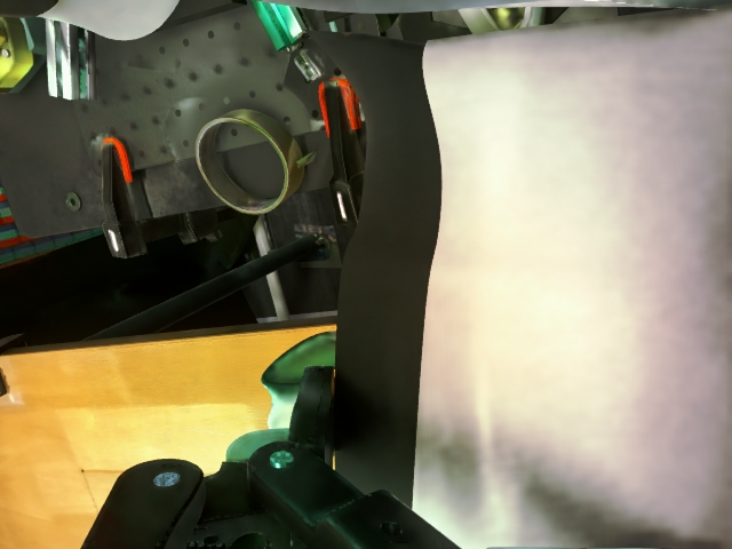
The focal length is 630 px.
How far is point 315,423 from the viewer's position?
0.413 ft

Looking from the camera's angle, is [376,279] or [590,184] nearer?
[590,184]

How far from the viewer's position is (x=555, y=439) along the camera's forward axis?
109 mm

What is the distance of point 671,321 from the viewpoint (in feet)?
0.313

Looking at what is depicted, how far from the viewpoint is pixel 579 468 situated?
0.352 feet

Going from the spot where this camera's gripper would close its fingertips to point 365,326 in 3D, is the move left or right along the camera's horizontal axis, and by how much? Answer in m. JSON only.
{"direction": "left", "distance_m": 0.032}

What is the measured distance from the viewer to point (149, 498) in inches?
3.87

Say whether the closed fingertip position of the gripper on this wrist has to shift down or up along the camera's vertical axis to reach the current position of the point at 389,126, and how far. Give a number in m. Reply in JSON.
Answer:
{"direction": "up", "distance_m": 0.063}

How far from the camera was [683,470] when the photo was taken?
0.097 m

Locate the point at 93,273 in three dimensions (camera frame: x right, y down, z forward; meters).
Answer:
(-0.535, -0.001, 1.246)

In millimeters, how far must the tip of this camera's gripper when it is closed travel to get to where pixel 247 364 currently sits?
431

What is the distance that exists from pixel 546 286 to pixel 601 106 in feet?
0.105

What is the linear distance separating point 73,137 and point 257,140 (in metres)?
0.215

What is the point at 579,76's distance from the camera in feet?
0.373

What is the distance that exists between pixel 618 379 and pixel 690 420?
12 millimetres

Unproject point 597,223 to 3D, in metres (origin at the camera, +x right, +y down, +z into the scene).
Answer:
(0.038, -0.008, 0.104)

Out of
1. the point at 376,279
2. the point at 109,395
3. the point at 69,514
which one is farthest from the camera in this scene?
the point at 69,514

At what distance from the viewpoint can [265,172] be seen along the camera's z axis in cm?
52.6

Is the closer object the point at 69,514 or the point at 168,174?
the point at 168,174

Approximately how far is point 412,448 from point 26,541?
85.8cm

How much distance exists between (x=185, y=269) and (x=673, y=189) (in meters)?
1.444

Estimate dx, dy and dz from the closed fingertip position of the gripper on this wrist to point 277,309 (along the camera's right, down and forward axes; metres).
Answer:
(-0.251, 0.057, 1.408)

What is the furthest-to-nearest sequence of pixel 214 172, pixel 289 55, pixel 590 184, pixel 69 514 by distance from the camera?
pixel 69 514
pixel 214 172
pixel 289 55
pixel 590 184

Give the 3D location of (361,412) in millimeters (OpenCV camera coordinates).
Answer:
(-1, 31, 144)

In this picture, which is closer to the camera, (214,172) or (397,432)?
(397,432)

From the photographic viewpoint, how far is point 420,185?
134 millimetres

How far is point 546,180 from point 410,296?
35 millimetres
